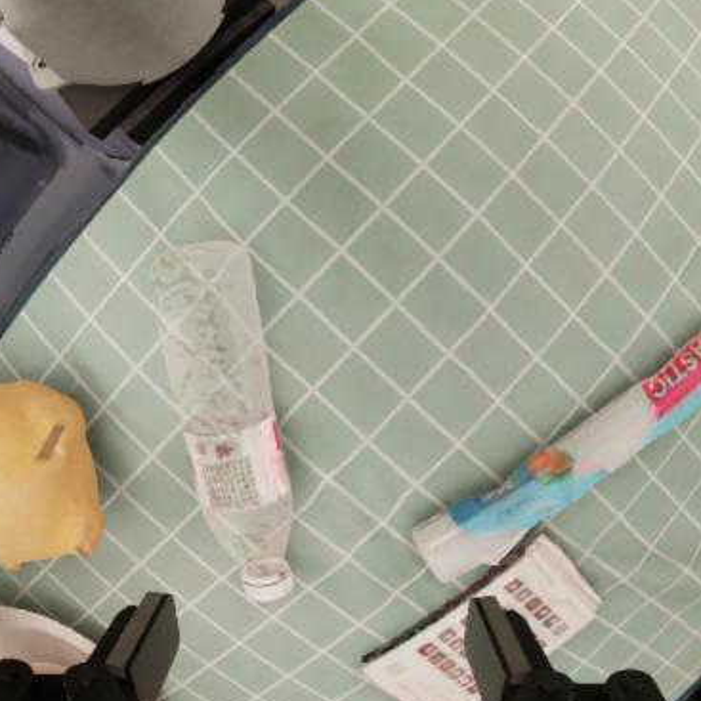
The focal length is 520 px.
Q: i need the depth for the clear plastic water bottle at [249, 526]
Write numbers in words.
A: Two hundred eighty-one millimetres.
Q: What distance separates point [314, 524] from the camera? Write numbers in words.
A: Three hundred forty millimetres.
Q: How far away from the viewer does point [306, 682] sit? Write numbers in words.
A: Three hundred fifty-nine millimetres.
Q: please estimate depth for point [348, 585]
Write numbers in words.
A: Three hundred forty-seven millimetres.
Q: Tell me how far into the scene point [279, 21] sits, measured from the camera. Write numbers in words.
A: Two hundred ninety-nine millimetres.
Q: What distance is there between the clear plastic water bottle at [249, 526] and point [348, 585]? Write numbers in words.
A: One hundred nine millimetres.
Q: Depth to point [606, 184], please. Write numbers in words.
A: Three hundred sixteen millimetres.
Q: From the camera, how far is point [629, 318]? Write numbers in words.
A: Three hundred twenty-eight millimetres.
